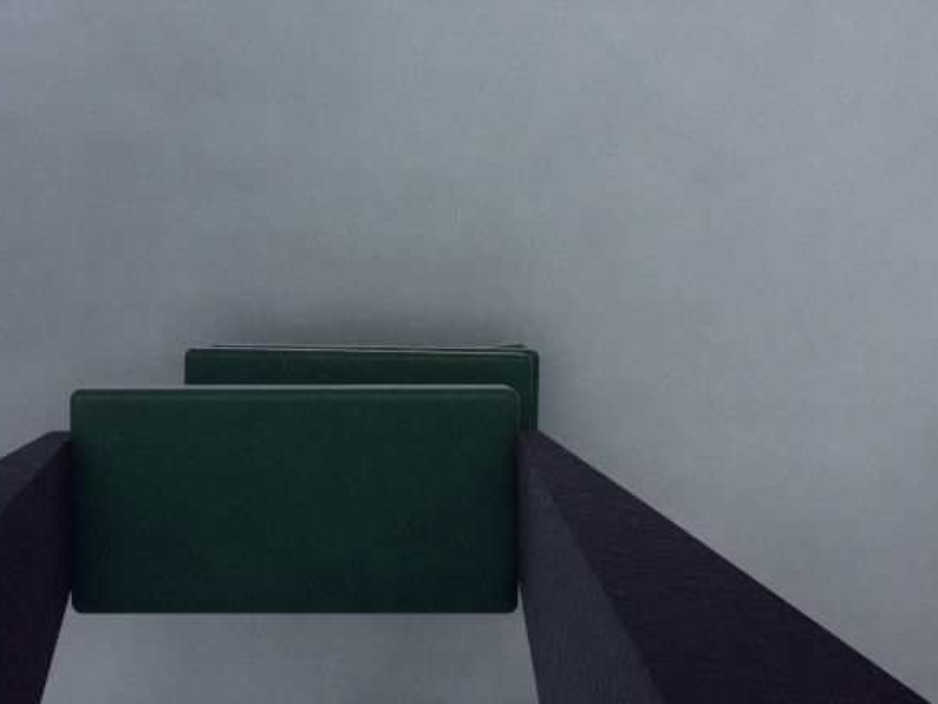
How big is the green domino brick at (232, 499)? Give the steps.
True span ≈ 4.2 cm
Edge pixels: (71, 499), (517, 499)
Span in pixels = 517 - 71 = 446 px
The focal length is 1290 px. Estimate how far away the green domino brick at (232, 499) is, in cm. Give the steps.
Distance = focal length × true span / span in pixels = 1290 × 4.2 / 446 = 12.1 cm
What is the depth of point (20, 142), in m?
0.177
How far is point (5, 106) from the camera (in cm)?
17.7
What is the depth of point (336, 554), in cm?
12.0
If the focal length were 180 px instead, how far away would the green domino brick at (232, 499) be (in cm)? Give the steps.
Distance = focal length × true span / span in pixels = 180 × 4.2 / 446 = 1.7 cm
